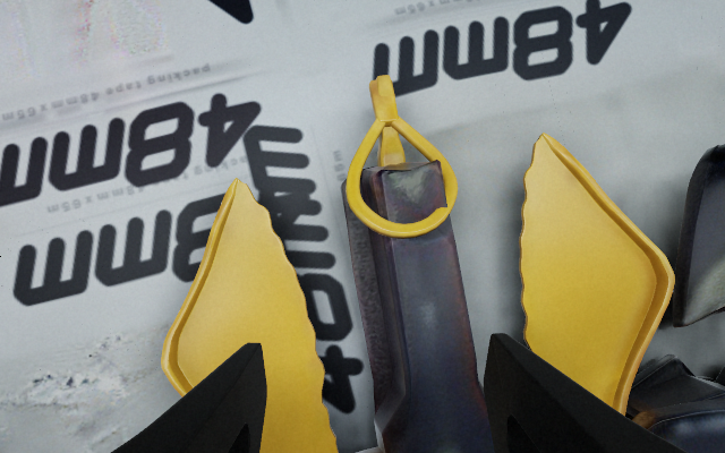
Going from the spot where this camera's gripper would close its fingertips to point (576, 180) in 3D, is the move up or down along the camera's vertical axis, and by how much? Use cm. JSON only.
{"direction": "up", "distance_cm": 4.2}

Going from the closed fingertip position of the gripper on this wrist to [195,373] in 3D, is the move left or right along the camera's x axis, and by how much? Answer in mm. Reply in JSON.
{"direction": "left", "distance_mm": 54}

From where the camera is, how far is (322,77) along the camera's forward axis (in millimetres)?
175

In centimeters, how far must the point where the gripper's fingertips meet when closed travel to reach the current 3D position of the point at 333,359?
7.3

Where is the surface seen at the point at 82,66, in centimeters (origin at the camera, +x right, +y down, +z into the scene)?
(-10.4, -5.9, 17.2)

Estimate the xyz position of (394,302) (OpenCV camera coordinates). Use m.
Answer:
(0.009, 0.022, 0.135)

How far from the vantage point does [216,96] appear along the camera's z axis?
17.2 cm

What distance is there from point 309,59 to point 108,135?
0.259 feet

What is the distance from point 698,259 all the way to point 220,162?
16.2 centimetres

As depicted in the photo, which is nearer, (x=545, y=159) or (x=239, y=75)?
(x=545, y=159)

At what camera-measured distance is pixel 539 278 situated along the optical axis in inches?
5.83

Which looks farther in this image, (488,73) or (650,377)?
(488,73)

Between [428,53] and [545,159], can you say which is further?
[428,53]

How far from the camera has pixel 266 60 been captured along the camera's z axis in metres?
0.175

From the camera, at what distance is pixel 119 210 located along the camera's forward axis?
16.6 centimetres

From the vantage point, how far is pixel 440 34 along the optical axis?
17.8 centimetres

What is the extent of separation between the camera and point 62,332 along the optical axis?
160mm

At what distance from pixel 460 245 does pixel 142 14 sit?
147 millimetres

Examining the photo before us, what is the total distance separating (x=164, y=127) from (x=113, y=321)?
0.071 meters

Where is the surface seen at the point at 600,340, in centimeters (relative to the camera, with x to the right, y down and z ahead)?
(7.5, 3.6, 14.7)

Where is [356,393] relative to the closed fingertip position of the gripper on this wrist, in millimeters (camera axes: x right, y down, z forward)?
(-5, 31, 68)

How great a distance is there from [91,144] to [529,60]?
0.547 feet

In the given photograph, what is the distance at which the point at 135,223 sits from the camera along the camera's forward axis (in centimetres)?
16.5

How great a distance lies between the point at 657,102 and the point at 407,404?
14.8 cm

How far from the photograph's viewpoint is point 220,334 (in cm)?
14.6
